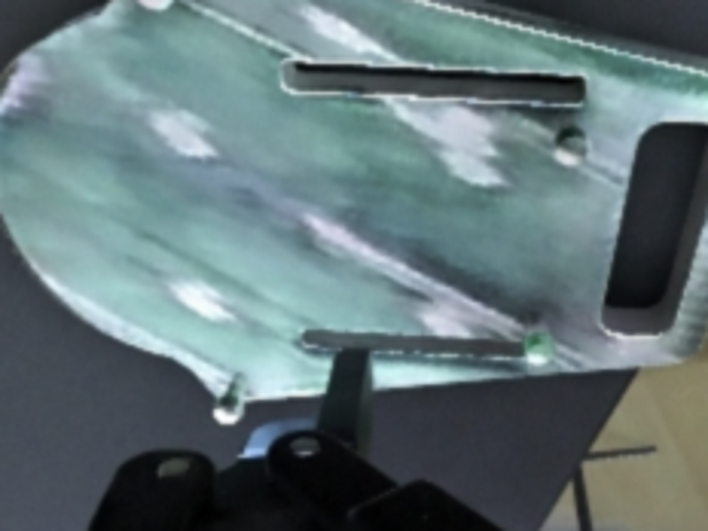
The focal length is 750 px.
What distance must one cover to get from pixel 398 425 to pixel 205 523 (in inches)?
10.42

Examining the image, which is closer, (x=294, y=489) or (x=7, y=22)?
(x=294, y=489)

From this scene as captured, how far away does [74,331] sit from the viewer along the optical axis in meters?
0.358

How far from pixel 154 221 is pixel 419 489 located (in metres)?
0.225

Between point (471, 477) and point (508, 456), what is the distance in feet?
0.080

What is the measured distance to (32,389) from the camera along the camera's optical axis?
380 millimetres

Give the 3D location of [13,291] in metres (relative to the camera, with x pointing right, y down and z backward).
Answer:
(-0.151, 0.014, -0.351)

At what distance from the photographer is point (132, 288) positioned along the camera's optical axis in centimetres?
31.4

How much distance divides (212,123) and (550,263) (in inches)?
5.25

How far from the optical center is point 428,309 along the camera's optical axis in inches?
11.81

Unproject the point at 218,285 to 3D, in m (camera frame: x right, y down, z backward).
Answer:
(-0.053, 0.009, -0.307)

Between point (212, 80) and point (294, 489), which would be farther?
point (212, 80)

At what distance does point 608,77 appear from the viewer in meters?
0.245

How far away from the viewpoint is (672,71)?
241 mm

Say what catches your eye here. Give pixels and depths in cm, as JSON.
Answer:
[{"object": "flat plate", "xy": [428, 230], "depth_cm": 28.2}]

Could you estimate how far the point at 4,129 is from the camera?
285mm

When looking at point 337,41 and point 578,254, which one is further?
point 578,254

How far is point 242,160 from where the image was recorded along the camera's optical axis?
0.912 feet
